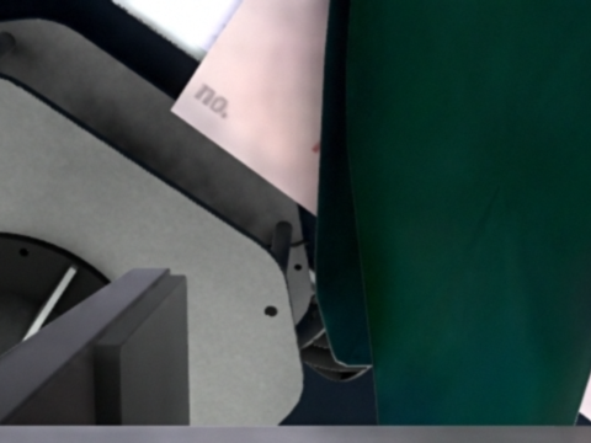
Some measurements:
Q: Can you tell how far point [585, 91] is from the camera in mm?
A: 188 mm, roughly.
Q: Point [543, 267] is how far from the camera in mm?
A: Point [543, 267] sits about 205 mm away.
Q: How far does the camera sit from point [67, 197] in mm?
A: Depth: 740 mm.
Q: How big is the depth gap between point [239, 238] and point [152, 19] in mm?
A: 532 mm, approximately.
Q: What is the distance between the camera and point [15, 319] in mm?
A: It's roughly 755 mm from the lens.
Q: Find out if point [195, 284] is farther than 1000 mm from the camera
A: no
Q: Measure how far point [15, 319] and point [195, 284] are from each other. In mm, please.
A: Estimated: 161 mm.
